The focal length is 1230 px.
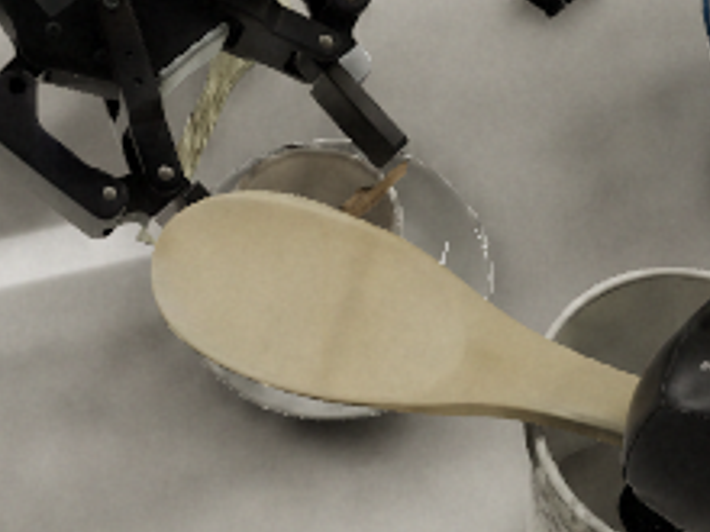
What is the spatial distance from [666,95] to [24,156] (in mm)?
290

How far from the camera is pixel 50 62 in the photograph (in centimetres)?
39.2

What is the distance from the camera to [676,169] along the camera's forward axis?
1.703 feet

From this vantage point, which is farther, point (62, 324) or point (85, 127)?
point (85, 127)

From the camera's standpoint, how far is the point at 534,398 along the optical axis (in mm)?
325

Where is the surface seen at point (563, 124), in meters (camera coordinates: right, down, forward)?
(0.091, -0.062, 0.530)

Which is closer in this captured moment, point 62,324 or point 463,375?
point 463,375

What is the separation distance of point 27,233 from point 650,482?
0.971ft

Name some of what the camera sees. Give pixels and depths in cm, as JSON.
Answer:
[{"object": "black rounded cube", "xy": [701, 433], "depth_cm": 27.5}, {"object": "wooden spoon", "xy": [224, 272], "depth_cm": 34.3}]

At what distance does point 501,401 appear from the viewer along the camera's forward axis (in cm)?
32.4

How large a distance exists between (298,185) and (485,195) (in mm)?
88

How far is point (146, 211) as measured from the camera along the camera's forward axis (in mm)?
393

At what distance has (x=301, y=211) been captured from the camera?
353 mm

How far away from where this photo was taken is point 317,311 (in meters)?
0.340

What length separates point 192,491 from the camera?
17.67 inches

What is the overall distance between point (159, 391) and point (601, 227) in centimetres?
19.0

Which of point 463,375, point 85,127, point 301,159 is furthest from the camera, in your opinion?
point 85,127

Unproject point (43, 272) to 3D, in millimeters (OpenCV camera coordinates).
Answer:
(-123, 2, 492)
